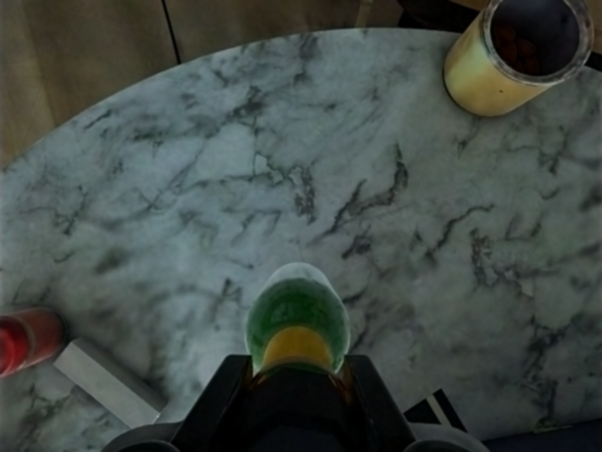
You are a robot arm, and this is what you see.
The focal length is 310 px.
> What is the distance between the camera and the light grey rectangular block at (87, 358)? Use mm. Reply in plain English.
The camera is 253 millimetres from the light grey rectangular block at (87, 358).
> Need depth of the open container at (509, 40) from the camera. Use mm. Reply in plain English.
It's about 276 millimetres away.
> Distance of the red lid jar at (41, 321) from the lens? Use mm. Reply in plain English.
About 249 millimetres.
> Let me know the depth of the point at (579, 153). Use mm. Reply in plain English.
Estimated at 290 millimetres.
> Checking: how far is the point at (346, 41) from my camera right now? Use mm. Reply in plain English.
Its depth is about 292 millimetres.
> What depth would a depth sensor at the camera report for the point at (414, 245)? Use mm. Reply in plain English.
I'd say 282 millimetres.
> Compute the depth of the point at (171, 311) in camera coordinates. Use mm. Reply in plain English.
It's roughly 274 millimetres from the lens.
